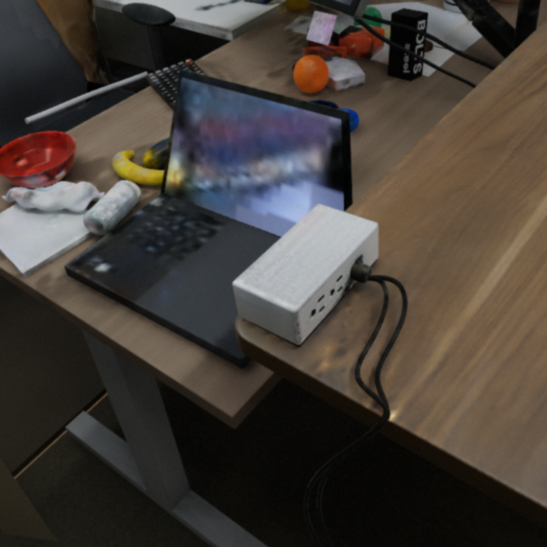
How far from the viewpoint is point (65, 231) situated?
974mm

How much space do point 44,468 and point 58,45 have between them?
120.0 cm

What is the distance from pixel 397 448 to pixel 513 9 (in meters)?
1.097

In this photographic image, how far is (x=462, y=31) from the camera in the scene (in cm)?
144.9

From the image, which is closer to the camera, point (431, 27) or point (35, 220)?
point (35, 220)

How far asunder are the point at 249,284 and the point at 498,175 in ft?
1.137

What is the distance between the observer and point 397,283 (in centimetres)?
55.7

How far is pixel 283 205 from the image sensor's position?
0.883 metres

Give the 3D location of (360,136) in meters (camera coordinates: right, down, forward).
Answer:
(0.159, -0.250, 1.132)

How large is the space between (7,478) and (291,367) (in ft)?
2.975

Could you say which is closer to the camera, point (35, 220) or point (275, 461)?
point (35, 220)

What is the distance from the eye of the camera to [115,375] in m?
1.057

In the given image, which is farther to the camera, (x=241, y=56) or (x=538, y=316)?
(x=241, y=56)

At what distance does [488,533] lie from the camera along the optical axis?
4.305ft

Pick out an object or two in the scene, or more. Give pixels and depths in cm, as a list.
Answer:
- crumpled tissue (58, 197): 99.2 cm
- small bottle (100, 224): 93.4 cm
- orange (311, 66): 123.0 cm
- red bowl (55, 149): 115.2 cm

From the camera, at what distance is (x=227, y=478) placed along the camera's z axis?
1.444 metres

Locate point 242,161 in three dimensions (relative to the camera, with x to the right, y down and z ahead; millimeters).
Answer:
(-45, -163, 896)

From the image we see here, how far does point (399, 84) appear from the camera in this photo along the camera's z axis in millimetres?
1274
